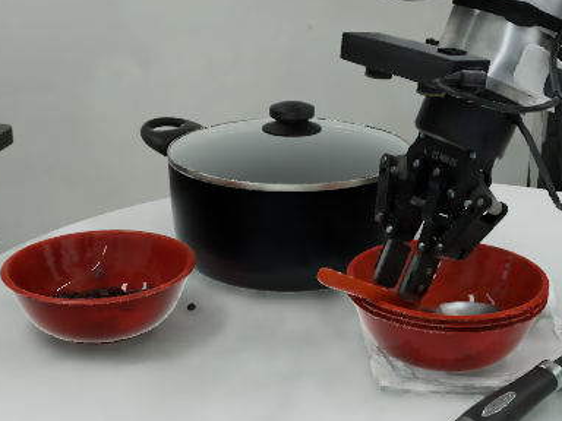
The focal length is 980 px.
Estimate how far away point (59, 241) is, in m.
0.894
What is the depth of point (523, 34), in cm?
71.7
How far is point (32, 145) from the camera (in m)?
2.289
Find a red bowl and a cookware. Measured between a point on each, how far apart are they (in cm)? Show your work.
Red bowl: pixel (88, 253), depth ≈ 90.7 cm
Cookware: pixel (284, 157), depth ≈ 91.3 cm
Difference in the image plane ≈ 20.2 cm
Depth difference = 91.3 − 90.7 = 0.6 cm
Total distance = √(difference in the image plane² + depth difference²) = √(20.2² + 0.6²) = 20.2 cm
